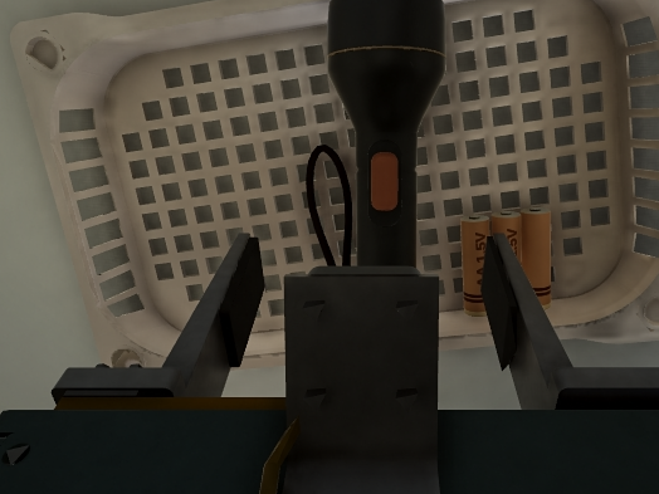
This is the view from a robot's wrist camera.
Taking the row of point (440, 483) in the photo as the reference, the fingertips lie above it.
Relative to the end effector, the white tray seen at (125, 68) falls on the left.
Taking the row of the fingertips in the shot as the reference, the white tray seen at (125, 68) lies above it.
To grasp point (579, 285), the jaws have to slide right.
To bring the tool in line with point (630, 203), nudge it right.
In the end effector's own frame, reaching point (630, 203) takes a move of 125 mm right, 11 mm down and 66 mm forward.
